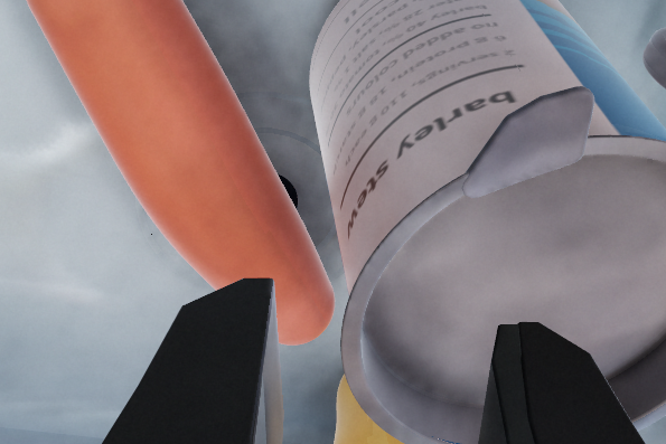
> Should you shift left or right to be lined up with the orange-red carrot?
For the orange-red carrot, it's left.
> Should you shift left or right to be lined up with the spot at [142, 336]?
For the spot at [142, 336], it's left.
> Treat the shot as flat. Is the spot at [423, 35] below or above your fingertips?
The spot at [423, 35] appears above the fingertips in the shot.
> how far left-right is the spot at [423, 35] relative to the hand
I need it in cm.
Approximately 0.8 centimeters to the right.
